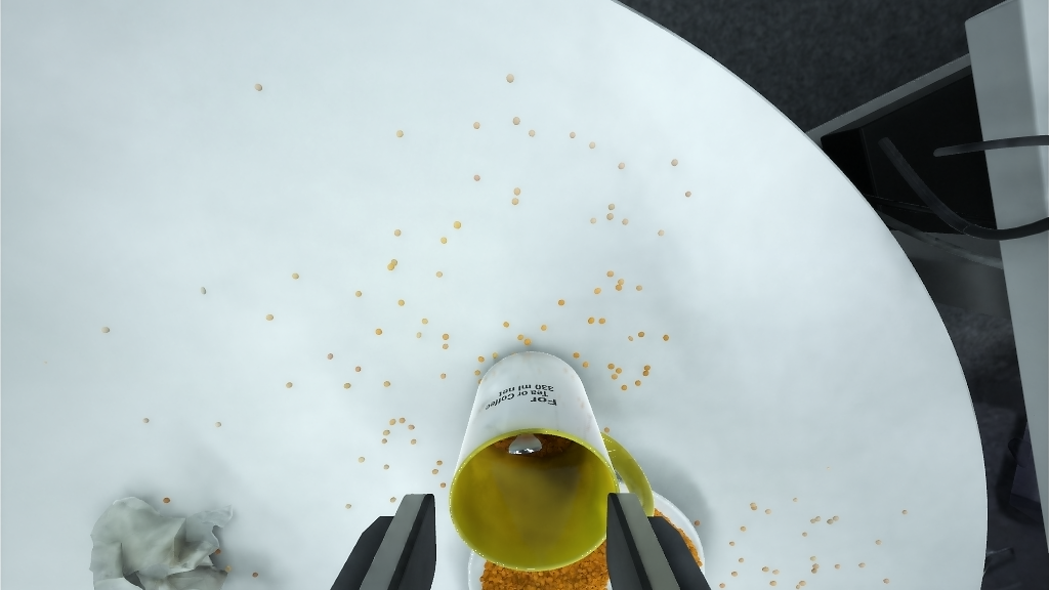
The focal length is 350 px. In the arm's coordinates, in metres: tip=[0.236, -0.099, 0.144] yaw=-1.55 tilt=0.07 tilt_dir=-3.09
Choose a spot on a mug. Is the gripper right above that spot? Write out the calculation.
Mug: at (487, 505)
Spot straight below the gripper: (523, 317)
Error right in the picture ≈ -0.021 m
Error up in the picture ≈ -0.091 m
Picture right, in the arm's axes = (cos(yaw), sin(yaw)) = (cos(-1.55), sin(-1.55)) = (0.021, -1.000)
Picture up, in the arm's axes = (-sin(yaw), cos(yaw)) = (1.000, 0.021)
Move = error right * picture right + error up * picture up = -0.021 * (0.021, -1.000) + (-0.091) * (1.000, 0.021) = (-0.091, 0.019) m
Target = tip + move = (0.236, -0.099) + (-0.091, 0.019) = (0.145, -0.080) m
Distance to move = sqrt((-0.091)^2 + 0.019^2) = 0.093 m
Lined up (within 0.02 m)? 0.093 >= 0.02, so no
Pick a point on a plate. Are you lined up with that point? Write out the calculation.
Plate: at (693, 536)
Spot straight below the gripper: (523, 317)
Error right in the picture ≈ 0.131 m
Error up in the picture ≈ -0.171 m
Picture right, in the arm's axes = (cos(yaw), sin(yaw)) = (cos(-1.55), sin(-1.55)) = (0.021, -1.000)
Picture up, in the arm's axes = (-sin(yaw), cos(yaw)) = (1.000, 0.021)
Move = error right * picture right + error up * picture up = 0.131 * (0.021, -1.000) + (-0.171) * (1.000, 0.021) = (-0.168, -0.135) m
Target = tip + move = (0.236, -0.099) + (-0.168, -0.135) = (0.068, -0.234) m
Distance to move = sqrt((-0.168)^2 + (-0.135)^2) = 0.216 m
Lined up (within 0.02 m)? 0.216 >= 0.02, so no
